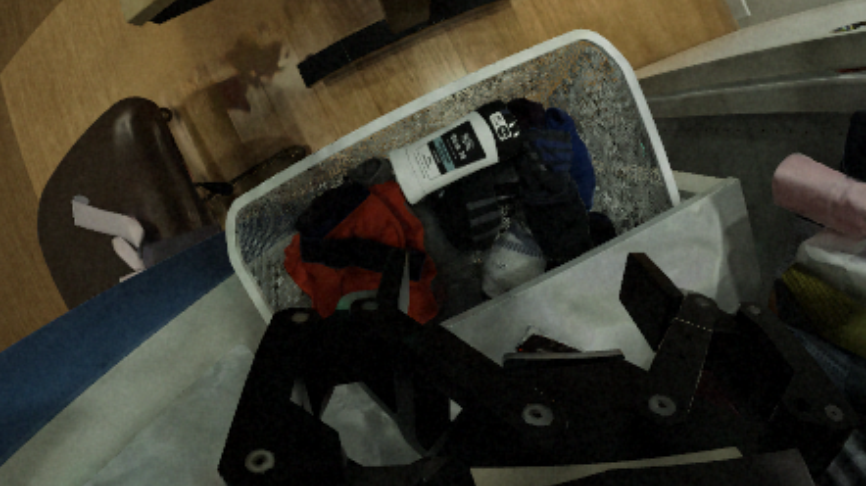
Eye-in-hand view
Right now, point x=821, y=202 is 253 millimetres from the gripper tips.
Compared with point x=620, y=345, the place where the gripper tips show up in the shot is higher.
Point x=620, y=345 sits 276 millimetres from the gripper's fingertips.
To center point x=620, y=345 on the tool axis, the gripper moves 147 millimetres right and 170 millimetres down.
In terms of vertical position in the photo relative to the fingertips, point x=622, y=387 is further down.
